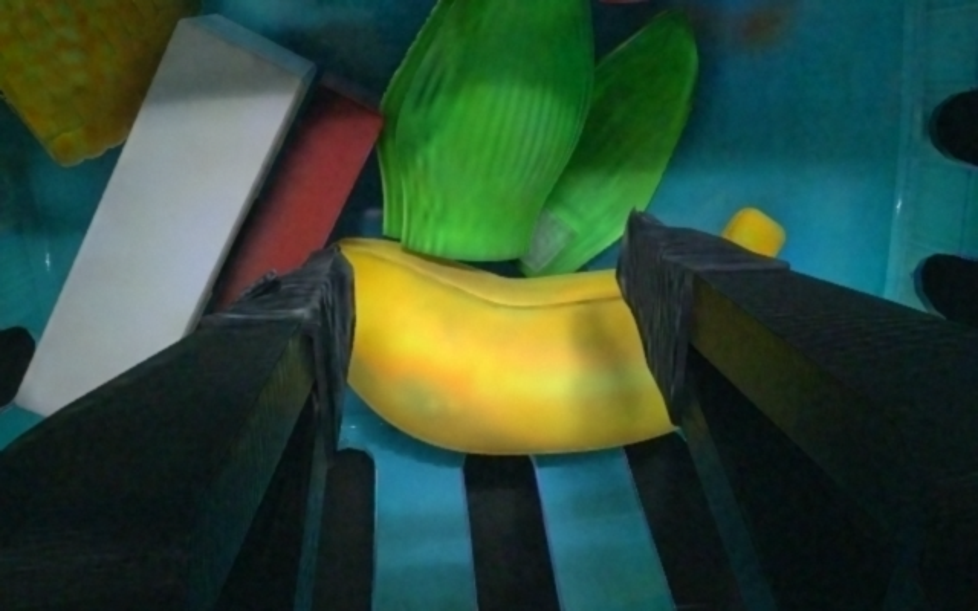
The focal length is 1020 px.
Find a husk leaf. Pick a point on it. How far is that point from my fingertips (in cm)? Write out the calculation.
Where the fingertips would meet: pixel (484, 257), depth: about 14.9 cm
Husk leaf: pixel (471, 92), depth: about 16.4 cm
Forward = object depth - fingertip depth = 16.4 - 14.9 = 1.5 cm
Right of the fingertips: about -0.2 cm
Down from the fingertips: about -2.7 cm
Distance = sqrt(forward^2 + right^2 + down^2) = sqrt(1.5^2 + (-0.2)^2 + (-2.7)^2) = 3.1 cm
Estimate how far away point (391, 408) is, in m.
0.182
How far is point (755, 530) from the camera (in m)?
0.114
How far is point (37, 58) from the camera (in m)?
0.151
